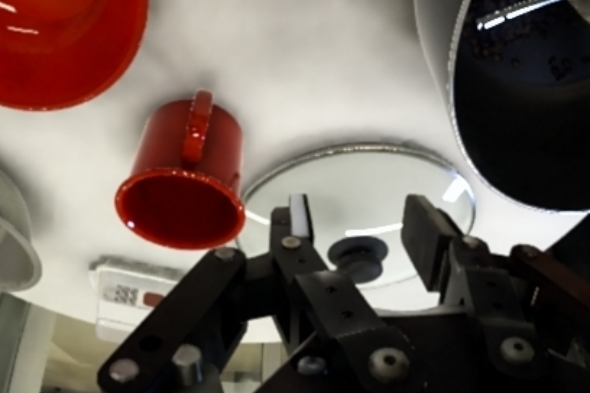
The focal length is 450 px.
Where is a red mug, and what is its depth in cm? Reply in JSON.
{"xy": [168, 166], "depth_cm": 27.3}
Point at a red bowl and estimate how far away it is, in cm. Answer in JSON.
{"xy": [23, 20], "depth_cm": 25.1}
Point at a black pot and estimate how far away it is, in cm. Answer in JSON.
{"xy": [514, 149], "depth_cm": 27.5}
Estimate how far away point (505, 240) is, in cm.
46.9
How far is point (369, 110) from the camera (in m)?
0.327
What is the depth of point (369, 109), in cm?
32.6
